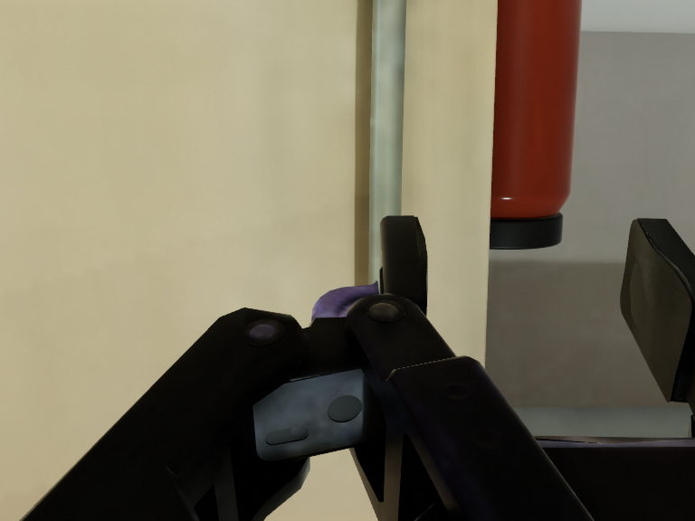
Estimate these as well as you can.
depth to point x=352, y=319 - 12 centimeters
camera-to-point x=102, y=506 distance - 9 centimeters
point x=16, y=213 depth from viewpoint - 33 centimeters
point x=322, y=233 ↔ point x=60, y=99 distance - 11 centimeters
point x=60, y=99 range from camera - 32 centimeters
